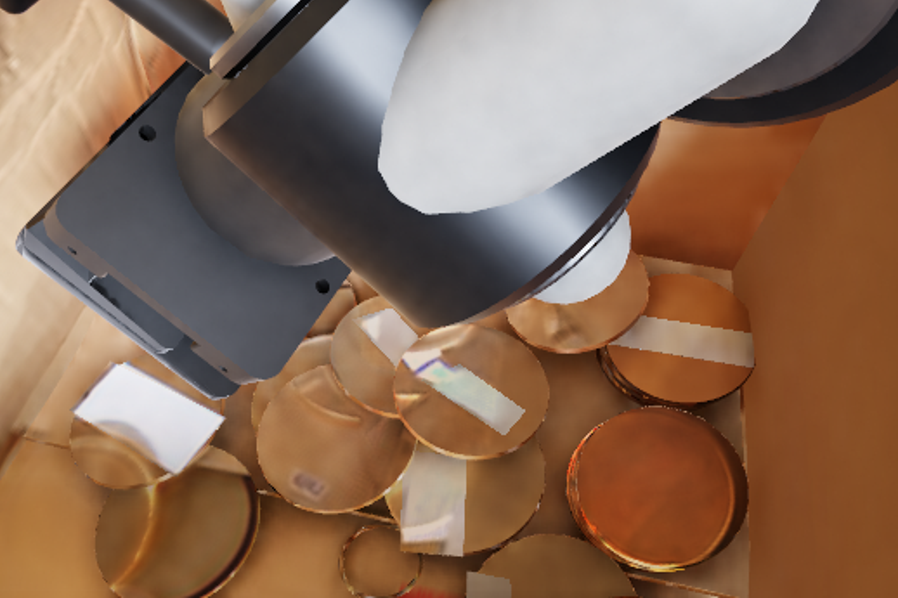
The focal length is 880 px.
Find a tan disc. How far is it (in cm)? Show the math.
Position in the image: (349, 458)
Opposite edges: (287, 501), (361, 407)
Size in pixels = √((361 - 287)² + (501 - 407)²) = 120 px
True size ≈ 3.6 cm
Distance = focal length · true size / size in pixels = 880 · 3.6 / 120 = 26.4 cm
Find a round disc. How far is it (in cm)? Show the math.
Position in the image: (701, 351)
Opposite edges: (641, 314), (745, 381)
Size in pixels = √((745 - 641)² + (381 - 314)²) = 124 px
True size ≈ 4.0 cm
Distance = focal length · true size / size in pixels = 880 · 4.0 / 124 = 28.4 cm
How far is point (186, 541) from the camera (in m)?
0.263
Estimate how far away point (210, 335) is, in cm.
21.3
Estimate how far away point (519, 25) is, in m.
0.098
